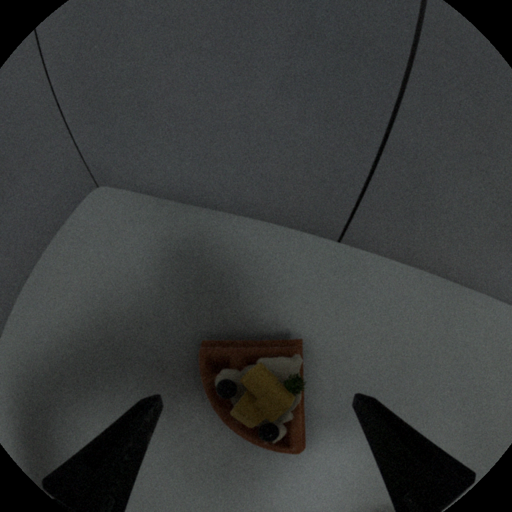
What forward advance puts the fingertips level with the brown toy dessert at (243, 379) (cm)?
I'd say 3.4 centimeters.
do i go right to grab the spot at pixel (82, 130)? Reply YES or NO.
NO
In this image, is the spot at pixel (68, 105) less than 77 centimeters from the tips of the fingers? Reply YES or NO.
YES
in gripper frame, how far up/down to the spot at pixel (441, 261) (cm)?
The gripper should go 5.2 centimeters up.
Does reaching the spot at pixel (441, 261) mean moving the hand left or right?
My answer: right.
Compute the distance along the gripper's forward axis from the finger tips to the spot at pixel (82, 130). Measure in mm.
Close to 145 millimeters.
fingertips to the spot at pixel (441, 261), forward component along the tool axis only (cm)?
Approx. 11.4 centimeters.
